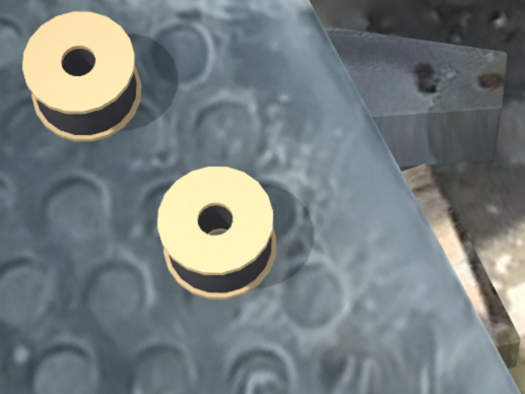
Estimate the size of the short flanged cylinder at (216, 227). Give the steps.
Actual size ≈ 3.0 cm
Edges: (202, 168), (234, 296)
Apparent size = √((234 - 202)² + (296 - 168)²) = 132 px
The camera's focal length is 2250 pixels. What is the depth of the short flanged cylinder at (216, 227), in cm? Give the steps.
Distance = focal length · actual size / apparent size = 2250 · 3.0 / 132 = 51.1 cm
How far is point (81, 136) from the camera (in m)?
0.526
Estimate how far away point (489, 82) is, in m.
1.519
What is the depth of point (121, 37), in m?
0.520
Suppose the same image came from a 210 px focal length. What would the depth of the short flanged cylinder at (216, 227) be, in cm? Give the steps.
Distance = focal length · actual size / apparent size = 210 · 3.0 / 132 = 4.8 cm
